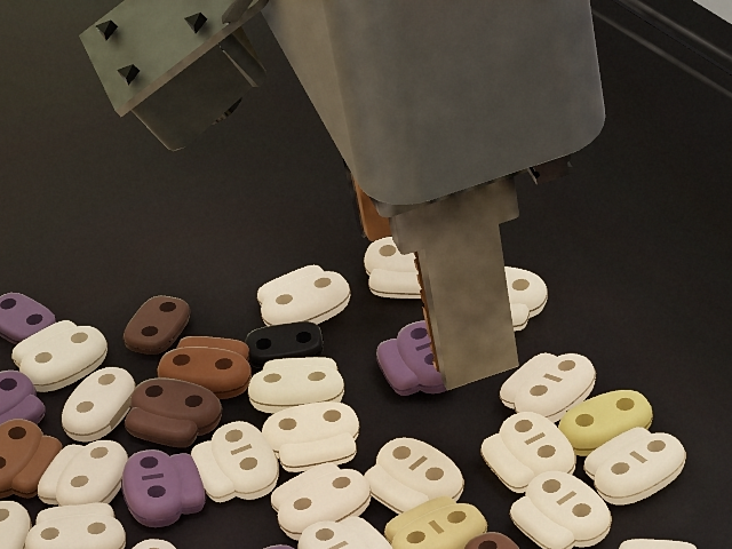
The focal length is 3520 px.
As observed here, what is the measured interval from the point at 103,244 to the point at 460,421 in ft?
0.340

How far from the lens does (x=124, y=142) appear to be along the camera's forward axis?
0.810 metres

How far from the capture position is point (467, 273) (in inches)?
26.85

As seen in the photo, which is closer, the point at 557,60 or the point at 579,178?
the point at 557,60

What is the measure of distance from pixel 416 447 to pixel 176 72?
10.1 centimetres

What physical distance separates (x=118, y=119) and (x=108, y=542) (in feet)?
0.497

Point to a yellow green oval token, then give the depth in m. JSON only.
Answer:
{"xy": [586, 428], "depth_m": 0.709}

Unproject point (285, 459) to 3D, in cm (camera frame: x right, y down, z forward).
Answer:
(-1.6, 3.7, 71.1)

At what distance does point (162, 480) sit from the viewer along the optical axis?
0.708 meters

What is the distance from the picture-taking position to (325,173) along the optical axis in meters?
0.794

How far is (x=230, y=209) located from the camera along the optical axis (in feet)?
2.581

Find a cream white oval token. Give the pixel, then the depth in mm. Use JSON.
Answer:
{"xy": [556, 519], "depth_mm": 689}

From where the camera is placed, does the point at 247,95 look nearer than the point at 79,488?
No

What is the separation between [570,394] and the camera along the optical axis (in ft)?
2.353

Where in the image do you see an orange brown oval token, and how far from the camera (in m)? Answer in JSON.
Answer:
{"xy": [215, 356], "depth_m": 0.737}

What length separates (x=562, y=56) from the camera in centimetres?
61.0

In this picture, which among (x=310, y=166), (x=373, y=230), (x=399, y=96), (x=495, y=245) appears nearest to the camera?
(x=399, y=96)

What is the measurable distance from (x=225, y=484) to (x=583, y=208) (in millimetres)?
117

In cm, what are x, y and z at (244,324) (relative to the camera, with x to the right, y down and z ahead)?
(-2.6, 1.1, 75.4)

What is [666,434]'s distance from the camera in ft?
2.314
